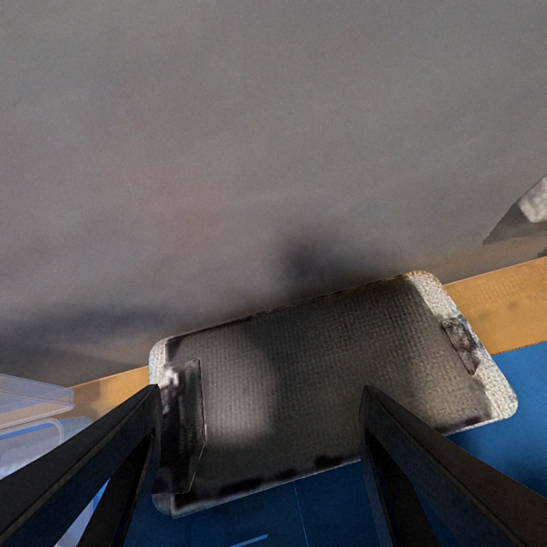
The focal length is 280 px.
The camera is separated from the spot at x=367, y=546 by 0.108 meters.
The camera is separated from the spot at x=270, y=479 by 0.109 meters.
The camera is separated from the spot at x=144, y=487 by 0.074 meters.
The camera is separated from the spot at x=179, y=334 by 0.145 meters.
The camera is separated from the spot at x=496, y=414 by 0.112 meters.
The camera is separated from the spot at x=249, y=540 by 0.110 meters.
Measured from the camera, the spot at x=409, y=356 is 0.126 meters away.
